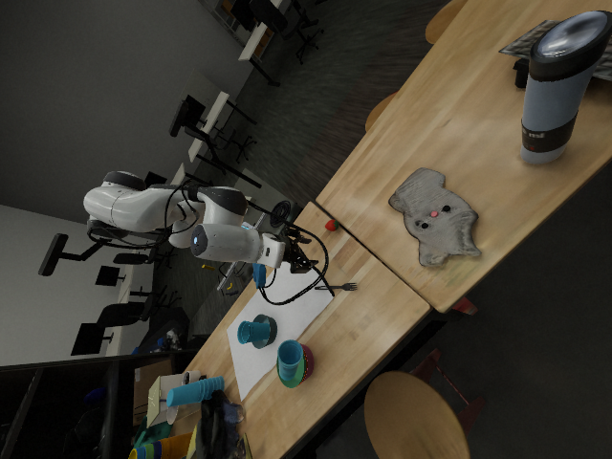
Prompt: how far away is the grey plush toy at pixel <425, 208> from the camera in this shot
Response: Around 0.565 meters.

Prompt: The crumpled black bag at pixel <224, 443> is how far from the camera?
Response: Around 0.728 meters.

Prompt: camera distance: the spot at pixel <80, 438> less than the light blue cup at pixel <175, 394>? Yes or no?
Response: No.

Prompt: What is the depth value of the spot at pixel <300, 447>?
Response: Around 1.601 meters.

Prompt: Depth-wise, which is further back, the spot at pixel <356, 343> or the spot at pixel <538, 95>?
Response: The spot at pixel <356, 343>.

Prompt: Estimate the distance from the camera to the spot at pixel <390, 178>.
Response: Around 0.687 meters.

